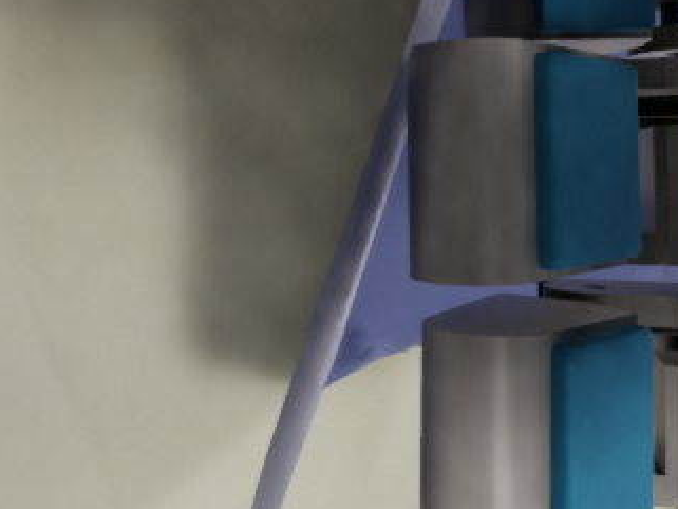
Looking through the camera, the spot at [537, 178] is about 0.076 m away.
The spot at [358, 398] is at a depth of 0.237 m.
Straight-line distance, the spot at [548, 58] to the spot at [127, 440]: 0.145 m.
